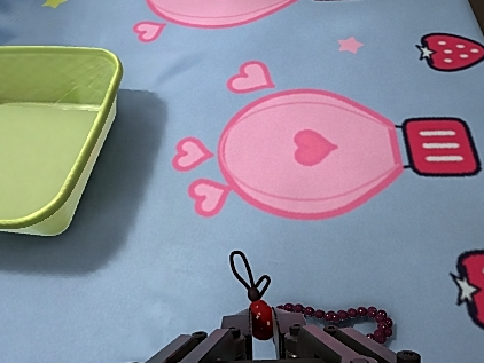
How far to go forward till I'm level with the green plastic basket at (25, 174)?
Roughly 13.8 cm.

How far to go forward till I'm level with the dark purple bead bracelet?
It's 3.9 cm.

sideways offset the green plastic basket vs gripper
Roughly 20.1 cm left for the green plastic basket.

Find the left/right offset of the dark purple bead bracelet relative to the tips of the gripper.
8.1 cm right, roughly.

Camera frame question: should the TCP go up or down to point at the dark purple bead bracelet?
Shift down, then it points at the dark purple bead bracelet.

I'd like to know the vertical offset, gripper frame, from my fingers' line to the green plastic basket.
Shift 7.8 cm up to line up.

